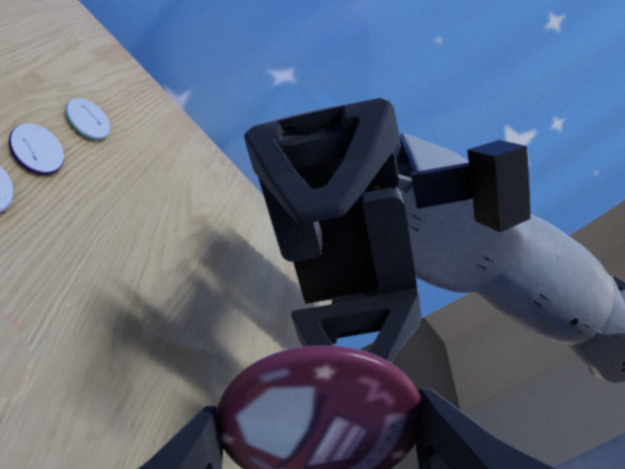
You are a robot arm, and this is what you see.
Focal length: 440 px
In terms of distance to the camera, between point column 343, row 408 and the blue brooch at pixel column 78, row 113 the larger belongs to the blue brooch at pixel column 78, row 113.
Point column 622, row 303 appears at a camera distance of 15.7 inches.
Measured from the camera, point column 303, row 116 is 7.5 inches away.
